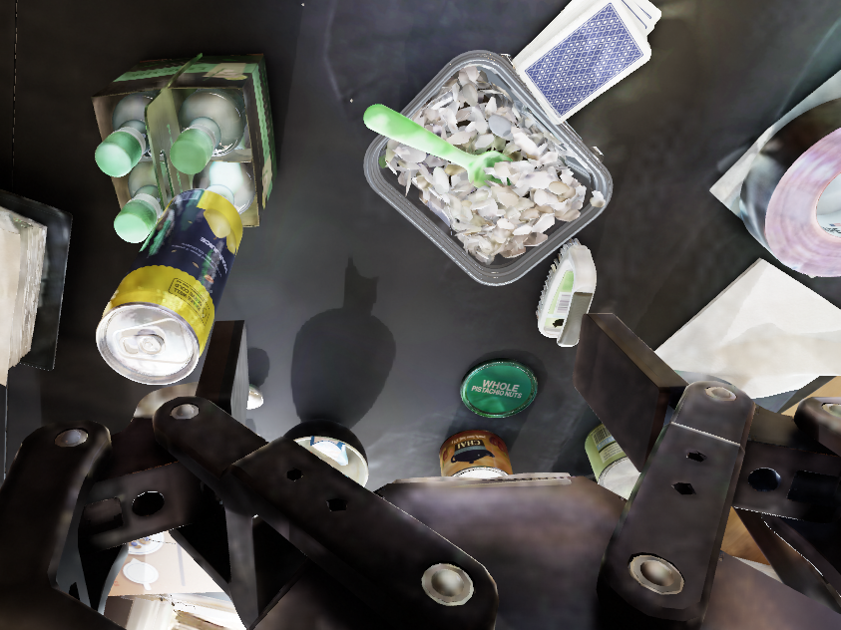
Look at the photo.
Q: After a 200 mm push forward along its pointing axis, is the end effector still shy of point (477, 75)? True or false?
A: true
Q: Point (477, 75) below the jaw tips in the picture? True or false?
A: false
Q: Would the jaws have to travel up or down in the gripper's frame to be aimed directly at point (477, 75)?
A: up
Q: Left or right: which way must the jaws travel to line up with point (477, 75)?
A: right
